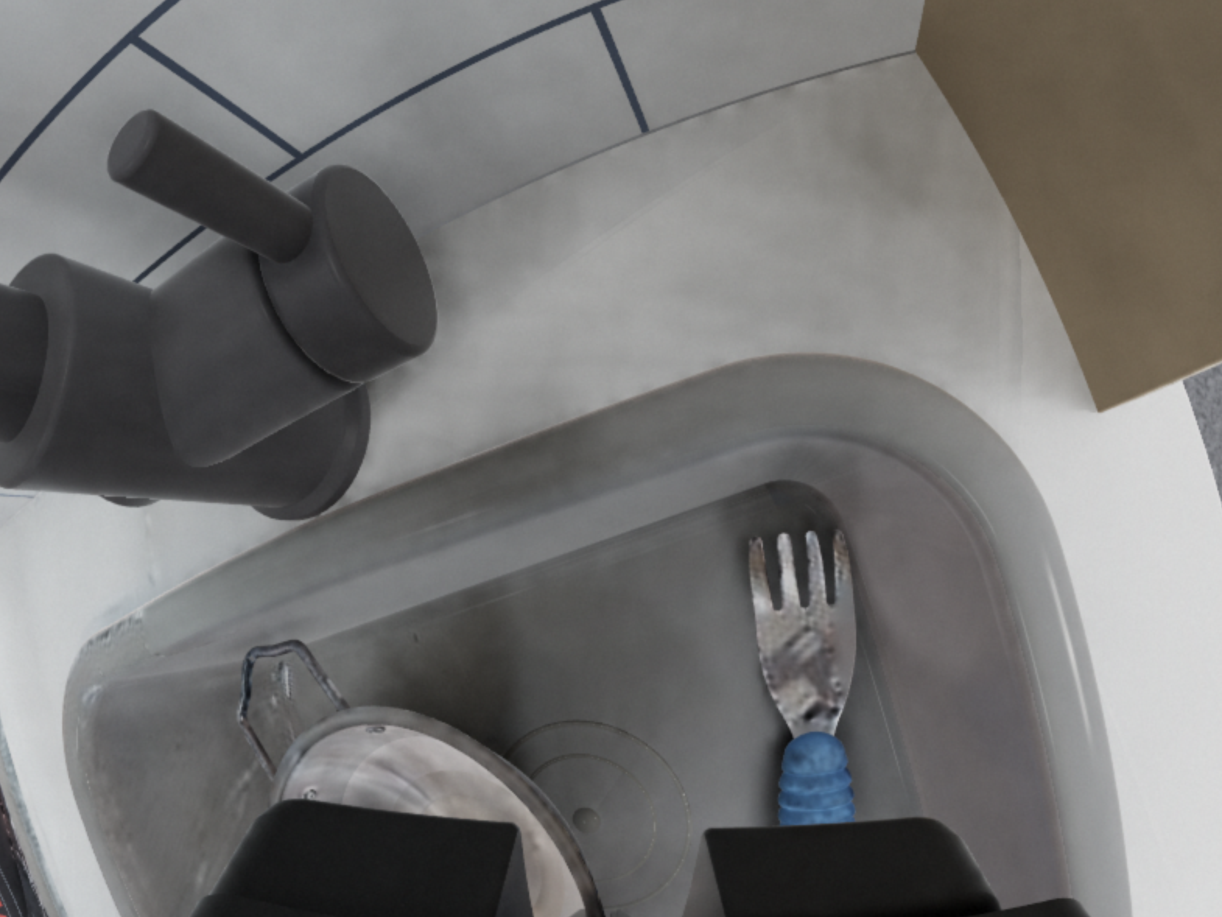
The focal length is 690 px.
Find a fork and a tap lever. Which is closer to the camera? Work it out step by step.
Fork: at (816, 681), depth ≈ 16.5 cm
Tap lever: at (338, 313), depth ≈ 7.2 cm
Comparison: 7.2 < 16.5
Answer: tap lever
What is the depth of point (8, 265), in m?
0.072
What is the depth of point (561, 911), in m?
0.153
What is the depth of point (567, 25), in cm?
8.1
